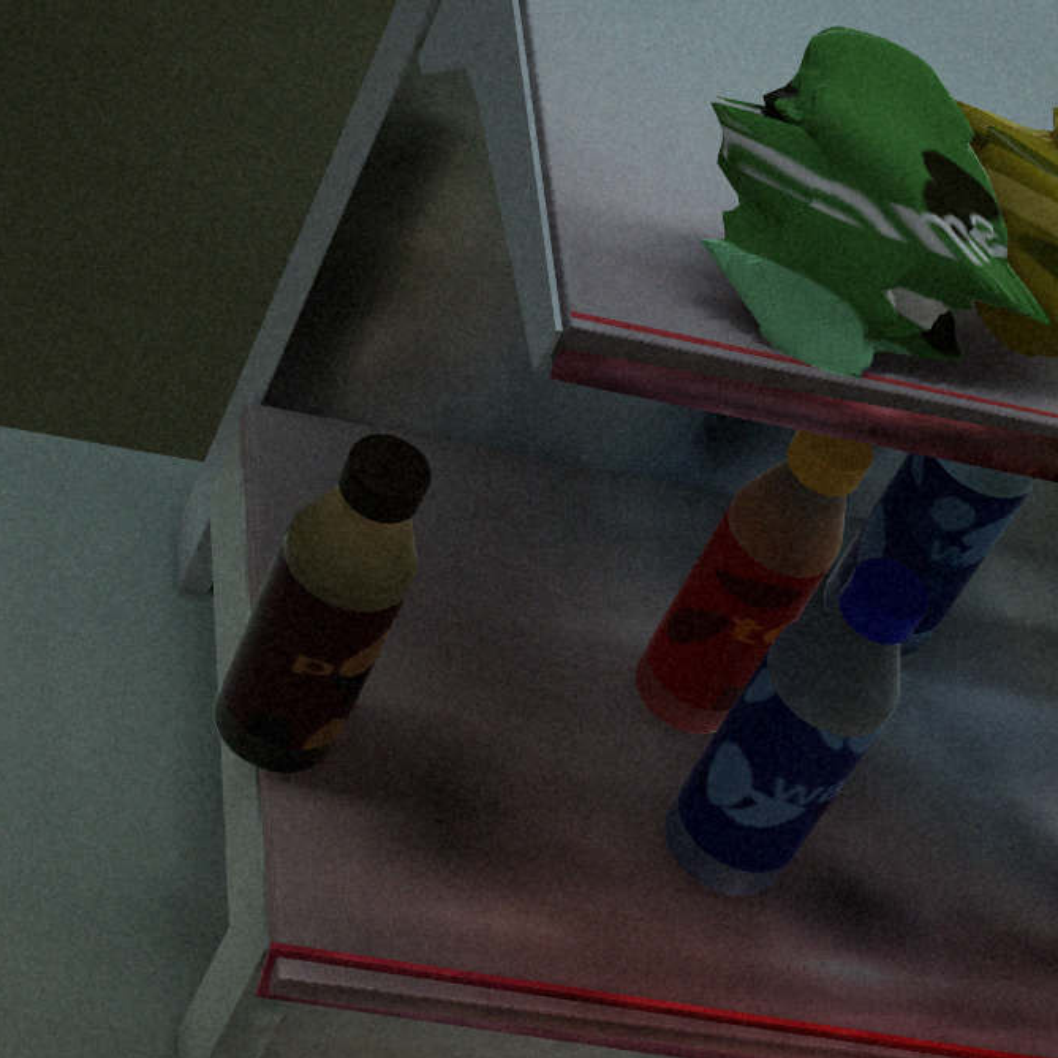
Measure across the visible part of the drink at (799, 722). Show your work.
Physical size ≈ 6.8 cm
Edge pixels: (744, 686), (858, 762)
Size in the image = √((858 − 744)² + (762 − 686)²) = 137 px
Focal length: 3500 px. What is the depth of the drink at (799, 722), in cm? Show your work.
Depth = focal length × physical size / size in the image = 3500 × 6.8 / 137 = 173.7 cm
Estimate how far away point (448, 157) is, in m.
1.770
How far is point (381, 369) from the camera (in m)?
1.886
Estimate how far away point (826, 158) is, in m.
1.444
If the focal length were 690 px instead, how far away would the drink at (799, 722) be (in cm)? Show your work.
Depth = focal length × physical size / size in the image = 690 × 6.8 / 137 = 34.2 cm
